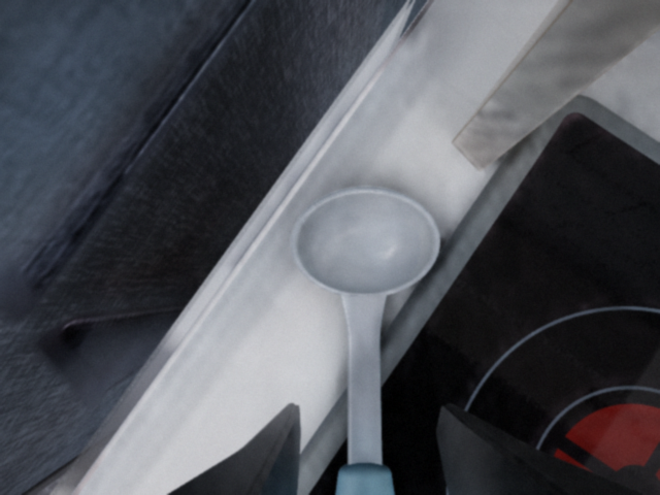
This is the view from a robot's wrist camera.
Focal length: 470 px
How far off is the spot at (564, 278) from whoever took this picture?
14.1cm
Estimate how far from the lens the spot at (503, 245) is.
14.2cm
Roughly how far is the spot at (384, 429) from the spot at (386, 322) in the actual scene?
3.1cm
